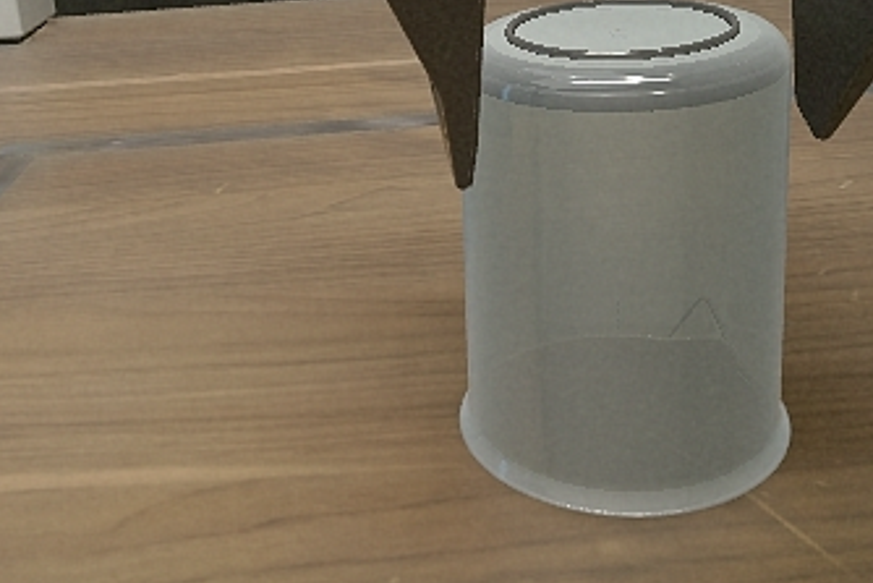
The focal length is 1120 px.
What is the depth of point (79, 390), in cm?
29.8
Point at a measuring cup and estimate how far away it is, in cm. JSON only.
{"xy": [646, 150], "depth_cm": 20.7}
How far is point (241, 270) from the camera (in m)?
0.359
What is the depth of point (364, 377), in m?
0.293
